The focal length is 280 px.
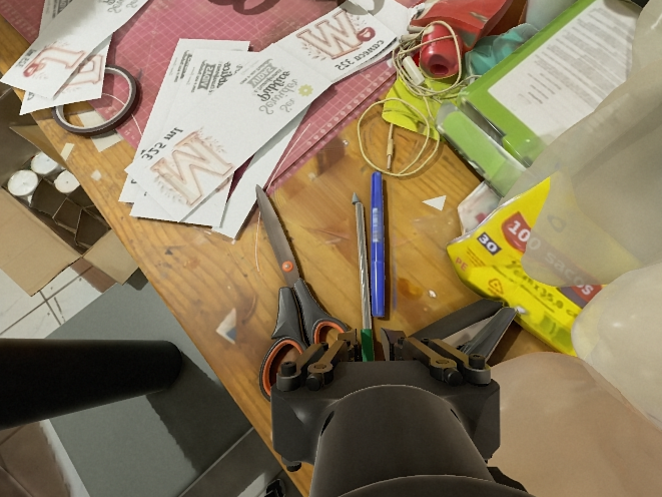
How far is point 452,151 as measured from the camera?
28.5cm

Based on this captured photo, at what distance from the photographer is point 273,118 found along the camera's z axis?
0.992 feet

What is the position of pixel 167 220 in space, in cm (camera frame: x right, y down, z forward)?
(-15.8, -2.6, 28.9)

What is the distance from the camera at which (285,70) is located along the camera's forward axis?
32.1cm

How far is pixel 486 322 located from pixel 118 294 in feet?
3.14

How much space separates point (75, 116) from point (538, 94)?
0.47 m

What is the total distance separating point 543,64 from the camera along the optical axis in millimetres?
241

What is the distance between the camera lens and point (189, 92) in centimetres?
32.7

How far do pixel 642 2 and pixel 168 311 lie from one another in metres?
1.00

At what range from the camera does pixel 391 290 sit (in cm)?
24.6

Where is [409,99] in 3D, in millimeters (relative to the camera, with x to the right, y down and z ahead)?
(85, -158, 306)

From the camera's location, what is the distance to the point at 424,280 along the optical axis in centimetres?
24.6

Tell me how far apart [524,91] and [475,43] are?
90mm

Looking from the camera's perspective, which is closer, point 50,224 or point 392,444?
point 392,444

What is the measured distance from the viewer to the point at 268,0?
37.4 cm

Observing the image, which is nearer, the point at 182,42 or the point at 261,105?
the point at 261,105

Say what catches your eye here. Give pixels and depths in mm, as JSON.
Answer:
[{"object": "slim rod", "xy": [367, 332], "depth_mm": 228}, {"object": "dark brown tape roll", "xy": [59, 114], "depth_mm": 333}, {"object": "white printed sheet", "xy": [343, 41], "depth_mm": 337}, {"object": "green carton", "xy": [602, 35], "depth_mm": 229}, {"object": "red pouch", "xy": [464, 5], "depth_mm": 285}]

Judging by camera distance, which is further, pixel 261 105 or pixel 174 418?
pixel 174 418
